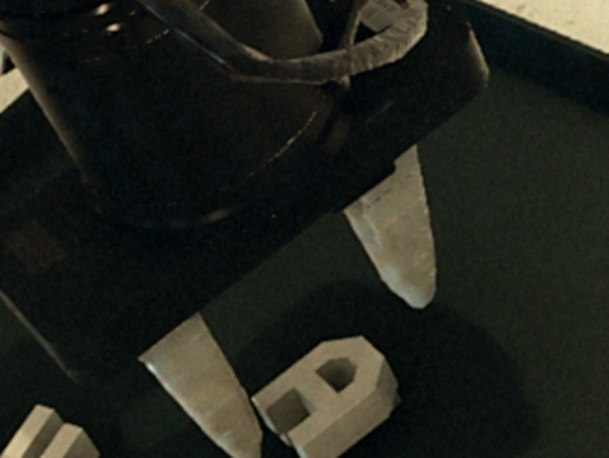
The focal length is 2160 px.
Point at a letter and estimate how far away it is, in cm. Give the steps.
Location: (316, 372)
Opposite edges: (297, 362), (367, 433)
Size in pixels = sqrt((367 - 297)^2 + (433 - 362)^2) = 100 px
Physical size: about 2.5 cm
Distance from the camera = focal length * physical size / size in pixels = 2160 * 2.5 / 100 = 54.0 cm
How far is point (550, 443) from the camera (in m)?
0.504
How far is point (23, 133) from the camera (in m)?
0.650
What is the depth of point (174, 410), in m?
0.561
